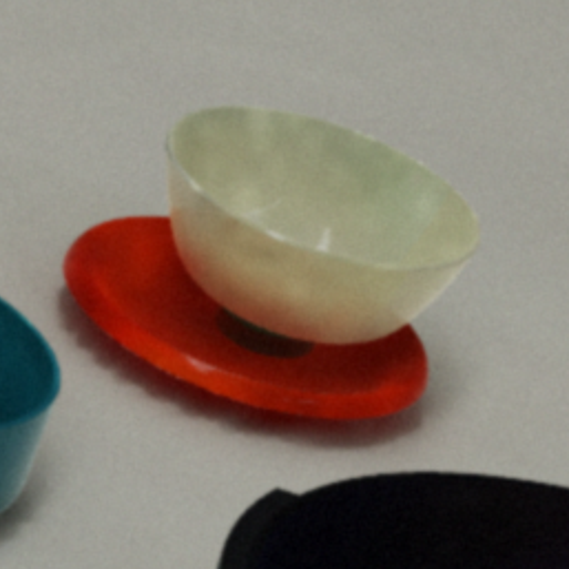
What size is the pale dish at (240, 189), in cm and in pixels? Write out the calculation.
Actual size ≈ 7.8 cm
Edge pixels: (173, 232), (479, 232)
Size in the image = 479 - 173 = 306 px
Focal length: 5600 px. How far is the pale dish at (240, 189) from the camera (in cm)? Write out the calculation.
Depth = focal length * actual size / size in the image = 5600 * 7.8 / 306 = 142.7 cm
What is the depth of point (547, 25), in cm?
169.0
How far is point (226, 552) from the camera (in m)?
0.596
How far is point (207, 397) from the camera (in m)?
1.354
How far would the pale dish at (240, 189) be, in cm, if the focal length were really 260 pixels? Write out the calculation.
Depth = focal length * actual size / size in the image = 260 * 7.8 / 306 = 6.6 cm
